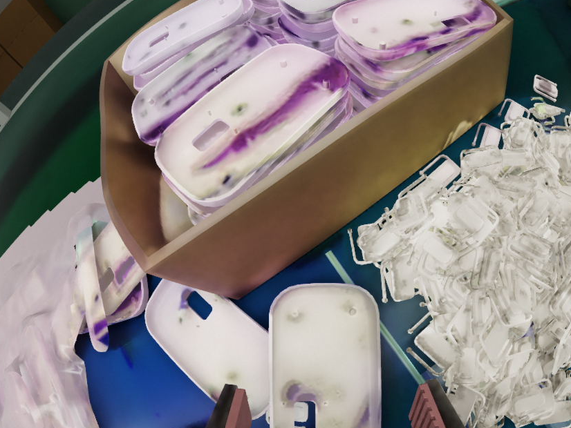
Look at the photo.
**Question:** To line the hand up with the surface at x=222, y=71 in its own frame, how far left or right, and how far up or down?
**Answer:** 5.8 cm to the left / 12.7 cm up

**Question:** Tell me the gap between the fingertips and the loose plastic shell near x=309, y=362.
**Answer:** 2.8 cm

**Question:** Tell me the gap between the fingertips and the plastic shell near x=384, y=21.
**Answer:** 16.9 cm

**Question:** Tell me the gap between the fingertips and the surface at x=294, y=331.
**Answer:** 3.8 cm

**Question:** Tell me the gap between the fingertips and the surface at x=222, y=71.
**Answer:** 16.5 cm

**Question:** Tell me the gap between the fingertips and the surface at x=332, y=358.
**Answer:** 2.8 cm

